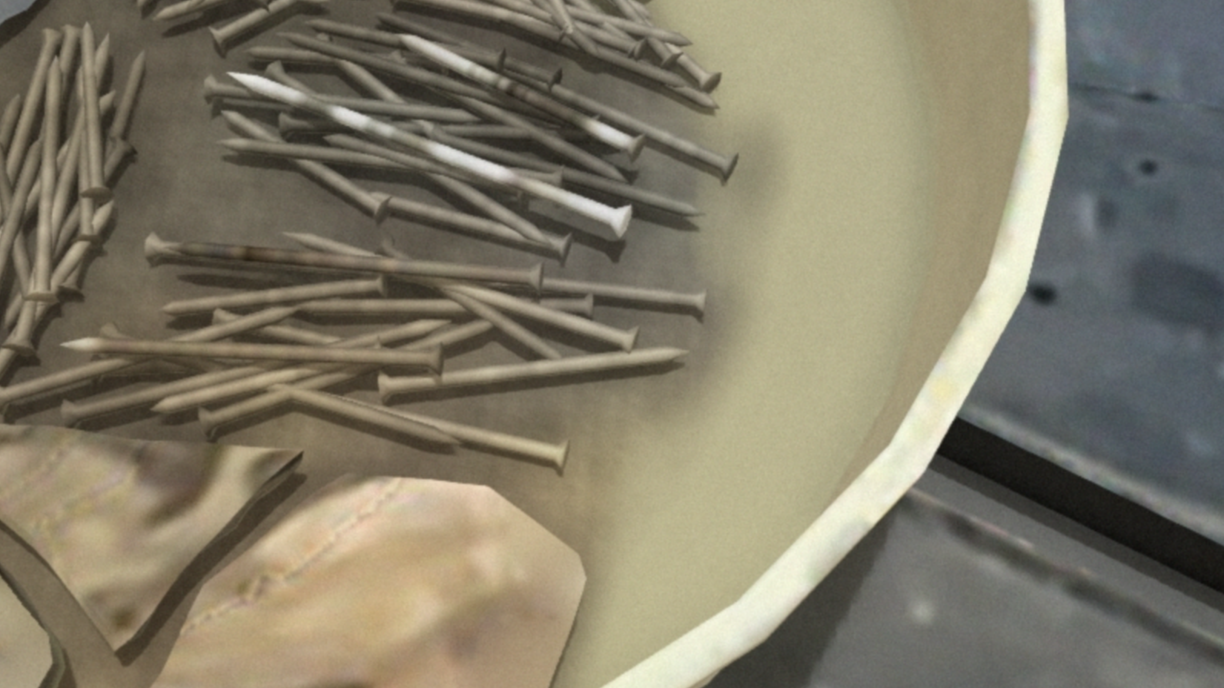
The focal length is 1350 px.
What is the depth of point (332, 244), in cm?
22.5
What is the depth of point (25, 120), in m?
0.241
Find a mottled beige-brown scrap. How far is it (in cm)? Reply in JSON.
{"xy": [146, 512], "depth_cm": 20.4}
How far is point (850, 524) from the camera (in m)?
0.157
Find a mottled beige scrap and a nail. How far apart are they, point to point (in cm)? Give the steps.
Mottled beige scrap: pixel (489, 608), depth ≈ 19.5 cm
Nail: pixel (192, 349), depth ≈ 21.4 cm
Gap across the image ≈ 6.1 cm
Depth gap = 21.4 - 19.5 = 1.9 cm
Total distance = sqrt(gap across the image^2 + depth gap^2) = sqrt(6.1^2 + 1.9^2) = 6.4 cm
